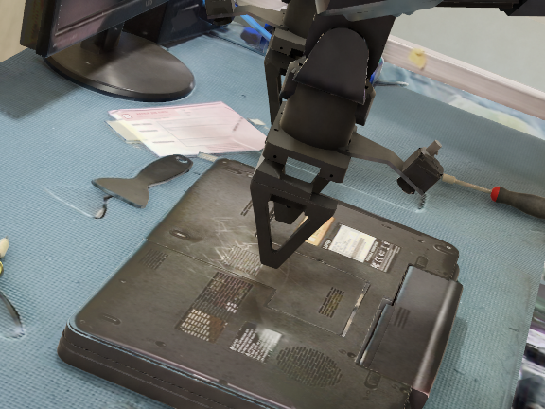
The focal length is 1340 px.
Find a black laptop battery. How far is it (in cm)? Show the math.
Pixel: (404, 351)
Opposite edges: (378, 320), (445, 350)
Size in pixels = √((445 - 378)² + (350 - 320)²) = 73 px
Actual size ≈ 5.9 cm
Depth = focal length · actual size / size in pixels = 1340 · 5.9 / 73 = 108.3 cm
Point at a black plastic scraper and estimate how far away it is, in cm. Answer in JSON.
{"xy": [171, 166], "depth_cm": 128.4}
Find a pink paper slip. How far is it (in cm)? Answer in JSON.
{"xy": [161, 127], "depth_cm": 136.2}
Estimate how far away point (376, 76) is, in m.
1.683
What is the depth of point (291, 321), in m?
1.038
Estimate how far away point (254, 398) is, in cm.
93.1
